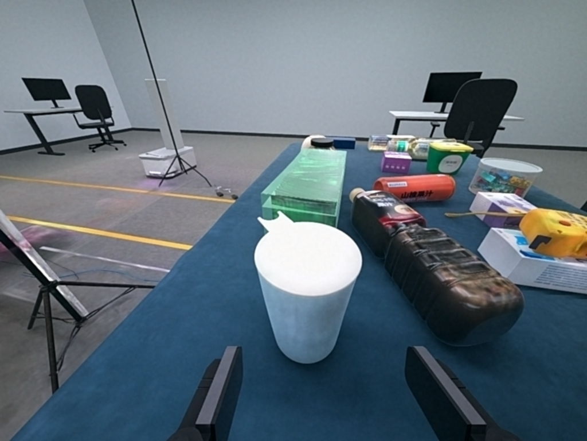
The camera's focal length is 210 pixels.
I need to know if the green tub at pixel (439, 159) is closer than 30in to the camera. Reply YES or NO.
YES
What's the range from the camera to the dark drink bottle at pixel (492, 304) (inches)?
6.5in
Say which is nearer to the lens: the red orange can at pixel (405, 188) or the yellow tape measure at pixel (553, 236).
the yellow tape measure
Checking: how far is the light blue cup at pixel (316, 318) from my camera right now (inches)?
5.6in
